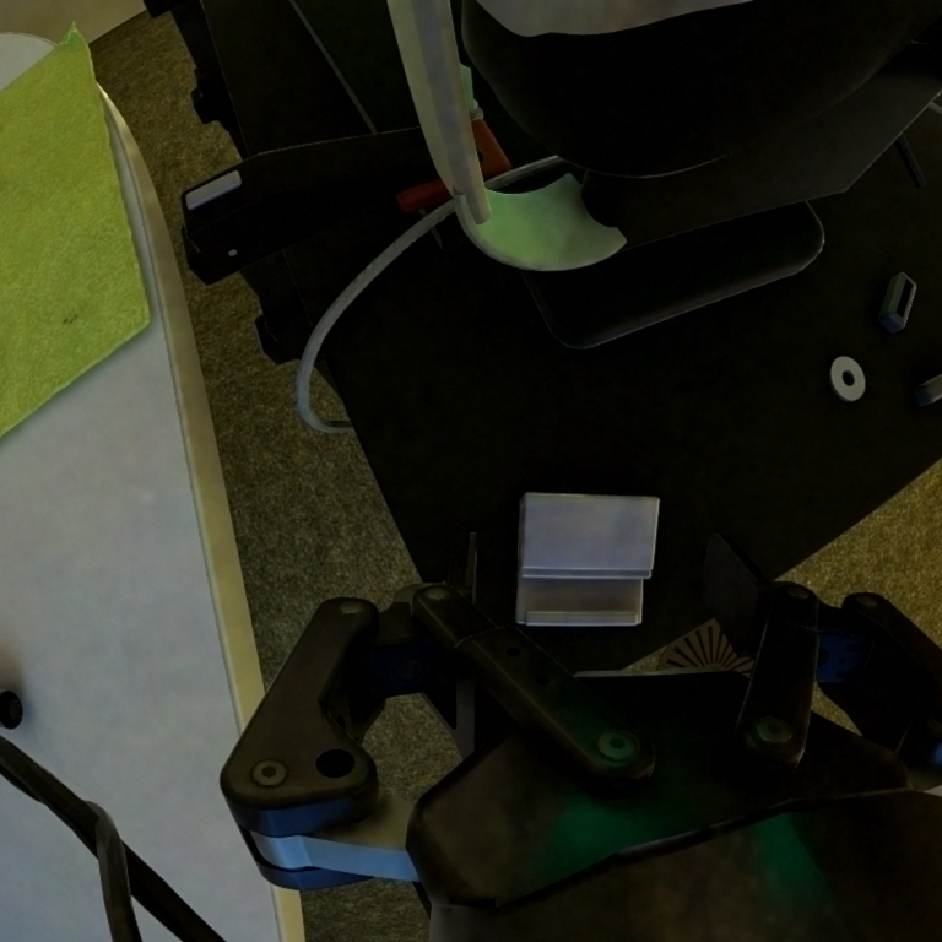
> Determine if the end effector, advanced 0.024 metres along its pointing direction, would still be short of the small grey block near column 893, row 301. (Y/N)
Y
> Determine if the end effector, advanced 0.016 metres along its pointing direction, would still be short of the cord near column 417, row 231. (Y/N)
Y
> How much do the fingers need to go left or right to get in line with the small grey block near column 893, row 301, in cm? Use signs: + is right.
14.4
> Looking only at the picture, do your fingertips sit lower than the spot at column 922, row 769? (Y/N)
N
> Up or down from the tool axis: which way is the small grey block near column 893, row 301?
up
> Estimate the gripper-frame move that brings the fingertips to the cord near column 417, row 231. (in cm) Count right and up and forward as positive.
-5.7, 10.1, 3.5
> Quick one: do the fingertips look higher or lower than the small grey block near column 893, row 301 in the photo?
lower
